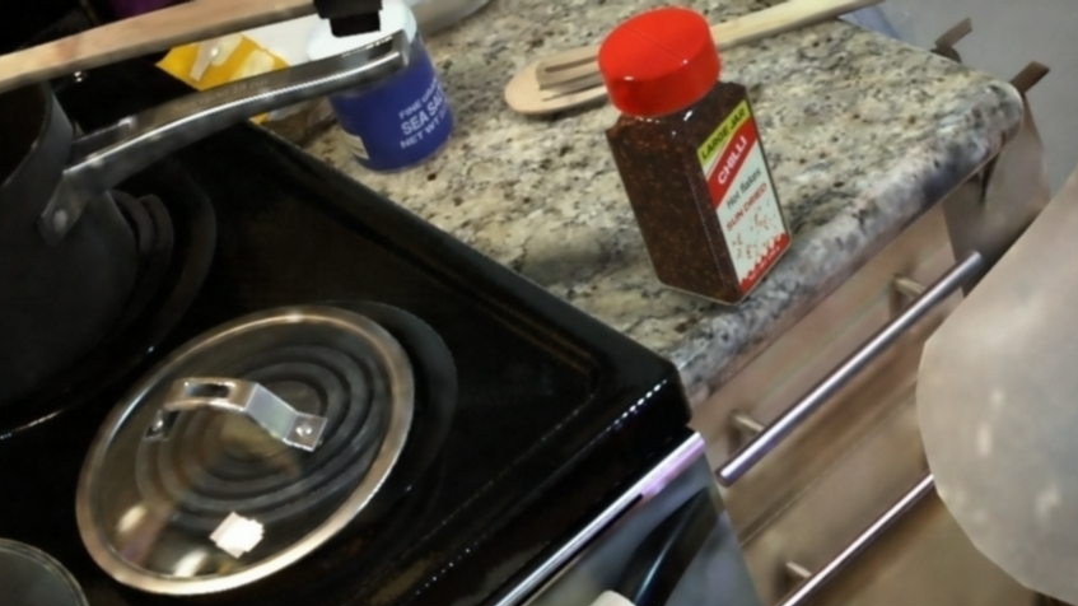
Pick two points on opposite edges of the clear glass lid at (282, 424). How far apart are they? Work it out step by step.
True size ≈ 17.7 cm
Edges: (90, 553), (399, 347)
Apparent size = √((399 - 90)² + (553 - 347)²) = 371 px
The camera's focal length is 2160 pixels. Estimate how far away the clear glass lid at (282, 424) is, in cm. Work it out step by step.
Depth = focal length × true size / apparent size = 2160 × 17.7 / 371 = 103.1 cm
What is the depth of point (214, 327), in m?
1.10
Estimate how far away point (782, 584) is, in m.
1.25
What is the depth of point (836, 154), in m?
1.16
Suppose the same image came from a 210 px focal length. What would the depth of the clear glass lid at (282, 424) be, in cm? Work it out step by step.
Depth = focal length × true size / apparent size = 210 × 17.7 / 371 = 10.0 cm
